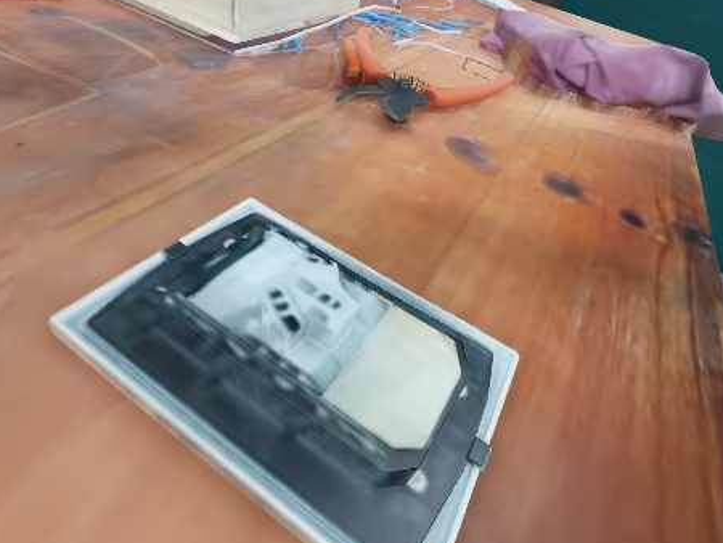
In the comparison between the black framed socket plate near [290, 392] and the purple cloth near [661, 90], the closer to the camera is the black framed socket plate.
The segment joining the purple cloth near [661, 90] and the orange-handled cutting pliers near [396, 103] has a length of 26.6 centimeters.
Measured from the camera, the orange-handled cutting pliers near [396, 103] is 25.6 centimeters away.
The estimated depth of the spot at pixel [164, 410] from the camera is 10.4 centimeters.
